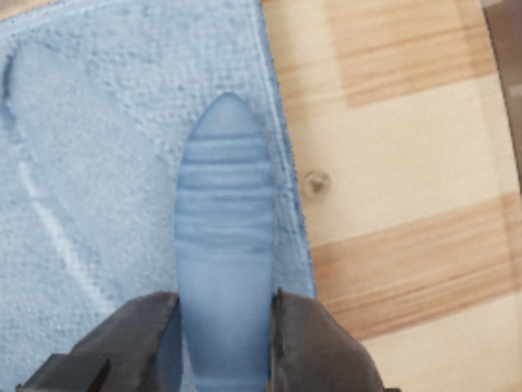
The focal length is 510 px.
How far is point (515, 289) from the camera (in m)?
0.128
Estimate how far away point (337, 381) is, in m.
0.070
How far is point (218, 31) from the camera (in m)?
0.111
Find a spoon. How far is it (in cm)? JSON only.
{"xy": [226, 146], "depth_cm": 10.3}
